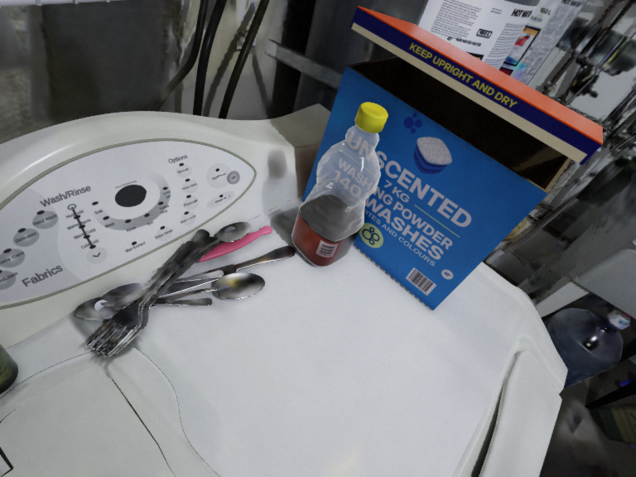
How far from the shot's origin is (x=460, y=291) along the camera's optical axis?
581mm

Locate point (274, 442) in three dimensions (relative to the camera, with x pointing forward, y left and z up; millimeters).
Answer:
(364, 46, -214)

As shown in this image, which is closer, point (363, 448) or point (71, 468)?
point (71, 468)

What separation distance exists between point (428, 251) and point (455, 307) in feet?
0.431

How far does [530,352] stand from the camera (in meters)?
0.561

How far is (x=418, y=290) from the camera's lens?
53.5 cm

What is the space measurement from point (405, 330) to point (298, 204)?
27.7 cm

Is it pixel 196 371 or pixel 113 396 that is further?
pixel 196 371

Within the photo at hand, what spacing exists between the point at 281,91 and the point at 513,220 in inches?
34.90

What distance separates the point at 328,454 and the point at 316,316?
163 mm

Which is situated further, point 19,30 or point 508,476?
point 19,30

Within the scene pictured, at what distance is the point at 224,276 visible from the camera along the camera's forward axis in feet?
1.534

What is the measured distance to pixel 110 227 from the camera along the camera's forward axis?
39.9cm

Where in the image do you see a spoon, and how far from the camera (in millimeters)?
(248, 281), 477 millimeters

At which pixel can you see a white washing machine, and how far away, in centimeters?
(517, 447), 47.7 centimeters

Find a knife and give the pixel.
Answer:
(269,257)

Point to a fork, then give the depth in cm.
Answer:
[128, 317], 38.5 cm

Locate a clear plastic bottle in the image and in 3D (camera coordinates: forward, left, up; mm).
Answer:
(330, 224), at (469, -16, 18)

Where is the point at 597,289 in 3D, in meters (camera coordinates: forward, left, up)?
(1.260, -1.013, -0.185)

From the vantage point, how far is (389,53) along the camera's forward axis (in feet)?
2.278

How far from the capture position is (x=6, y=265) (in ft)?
1.090

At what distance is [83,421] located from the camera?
1.065 feet
